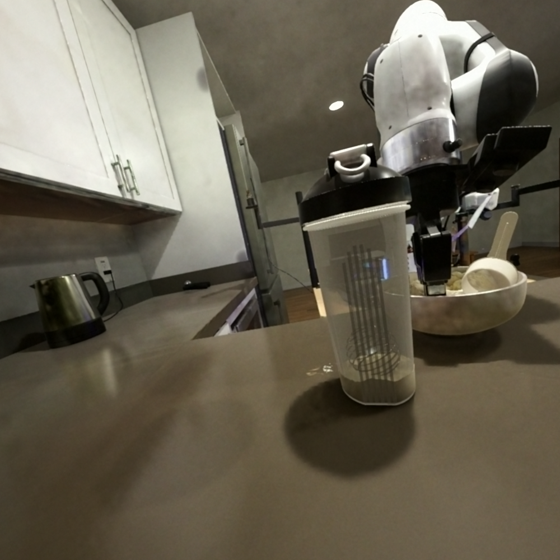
Operator: depth of the clear shaker bottle @ x=364, y=259
Answer in cm. Tell me briefly.
Robot: Somewhere near 18.7 centimeters.
Operator: Under 50 centimeters from the camera, the powder @ x=356, y=388? (yes/no)
Robot: Yes.
Operator: The cabinet door @ x=120, y=109 and the white plastic scoop @ x=487, y=277: which is further from the camera? Tell me briefly.
Robot: The cabinet door, it's more distant.
Operator: Determine whether the white bowl @ x=472, y=307 is located at a distance greater than 40 centimeters from the camera. (yes/no)
Robot: No.
Operator: What's the distance from my viewpoint to the kettle @ x=51, y=293? Answer in cm. Tell me briefly.
Robot: About 65.8 centimeters.
Operator: The spot at x=235, y=443 — depth? Answer in cm. Tell me briefly.
Robot: Somewhere near 20.7 centimeters.
Operator: How far from the camera would you say the spot at x=333, y=474 is? Answer in cm. Tell me briefly.
Robot: The spot at x=333, y=474 sits about 16.3 centimeters away.
